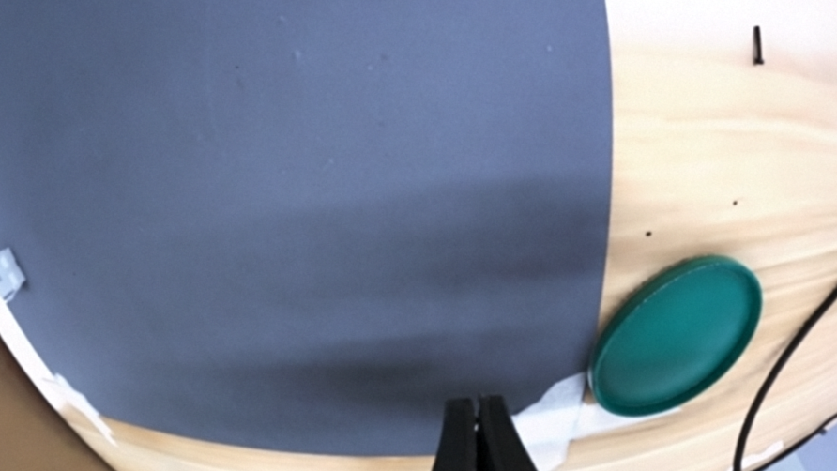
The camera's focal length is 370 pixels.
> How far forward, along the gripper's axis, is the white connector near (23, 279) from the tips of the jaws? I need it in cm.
3.8 centimetres from the fingertips.
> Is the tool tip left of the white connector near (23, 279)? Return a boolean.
False
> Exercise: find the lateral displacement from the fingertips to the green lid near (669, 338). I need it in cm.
From here, 8.4 centimetres right.
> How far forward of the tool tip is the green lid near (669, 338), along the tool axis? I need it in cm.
The green lid near (669, 338) is 3.3 centimetres ahead.
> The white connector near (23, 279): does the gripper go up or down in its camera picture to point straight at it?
Shift up, then it points at the white connector near (23, 279).
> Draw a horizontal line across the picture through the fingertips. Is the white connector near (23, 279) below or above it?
The white connector near (23, 279) appears above the fingertips in the picture.
